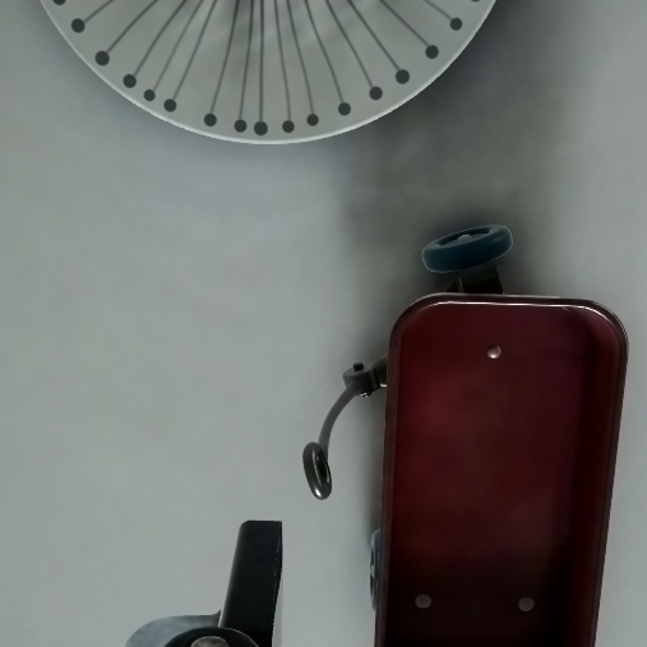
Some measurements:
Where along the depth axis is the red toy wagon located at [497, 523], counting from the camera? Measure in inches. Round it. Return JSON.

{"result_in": 9}

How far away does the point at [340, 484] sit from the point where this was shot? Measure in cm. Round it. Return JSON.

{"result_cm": 25}

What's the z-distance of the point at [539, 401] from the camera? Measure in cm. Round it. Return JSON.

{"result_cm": 22}

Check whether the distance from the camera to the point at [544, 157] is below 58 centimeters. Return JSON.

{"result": true}

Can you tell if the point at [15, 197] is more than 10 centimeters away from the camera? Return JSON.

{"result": true}

